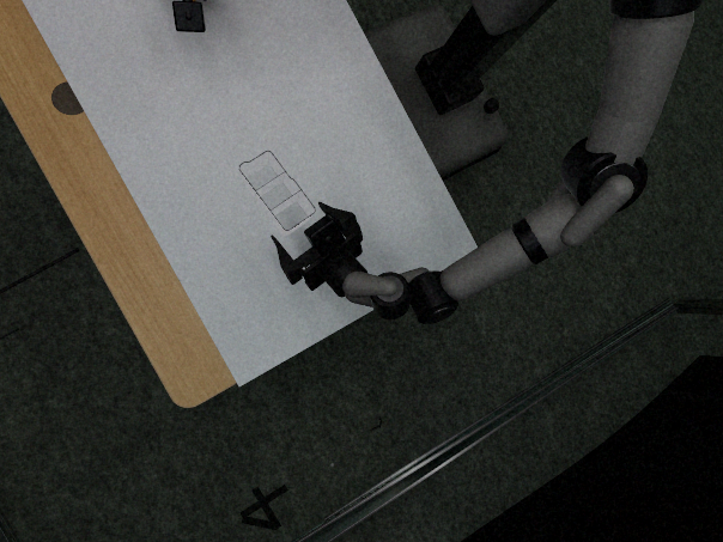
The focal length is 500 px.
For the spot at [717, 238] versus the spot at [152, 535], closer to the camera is the spot at [152, 535].
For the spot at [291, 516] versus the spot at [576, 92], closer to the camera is the spot at [291, 516].
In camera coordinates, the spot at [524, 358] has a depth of 1.65 meters.
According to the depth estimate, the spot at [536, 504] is 1.56 meters from the camera.
